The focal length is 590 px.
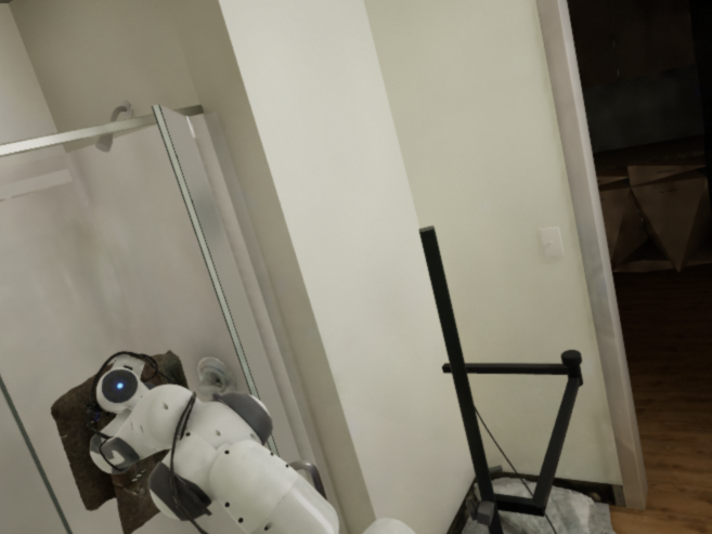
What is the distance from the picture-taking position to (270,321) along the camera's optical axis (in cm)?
190.5

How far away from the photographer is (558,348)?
2317 millimetres

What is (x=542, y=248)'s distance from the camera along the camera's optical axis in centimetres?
220.1

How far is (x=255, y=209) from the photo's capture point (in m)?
1.764

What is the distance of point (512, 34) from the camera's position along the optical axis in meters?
1.975

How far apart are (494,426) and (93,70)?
2093mm

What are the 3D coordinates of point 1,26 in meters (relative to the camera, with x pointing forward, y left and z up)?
(1.954, 1.171, 0.796)

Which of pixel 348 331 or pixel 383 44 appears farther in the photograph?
pixel 383 44

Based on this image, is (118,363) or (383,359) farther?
(383,359)

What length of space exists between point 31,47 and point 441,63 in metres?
1.413

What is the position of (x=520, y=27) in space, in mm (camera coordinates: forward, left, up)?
(1954, -554, 806)

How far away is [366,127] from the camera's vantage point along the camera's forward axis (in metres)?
2.141

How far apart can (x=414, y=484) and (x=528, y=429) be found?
607 mm

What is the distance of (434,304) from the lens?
8.151ft

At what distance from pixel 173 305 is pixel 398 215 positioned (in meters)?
0.896

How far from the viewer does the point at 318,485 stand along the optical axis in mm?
1291

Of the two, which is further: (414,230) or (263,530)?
(414,230)

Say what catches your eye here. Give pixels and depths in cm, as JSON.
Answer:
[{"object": "shower door", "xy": [214, 268], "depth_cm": 107.8}]
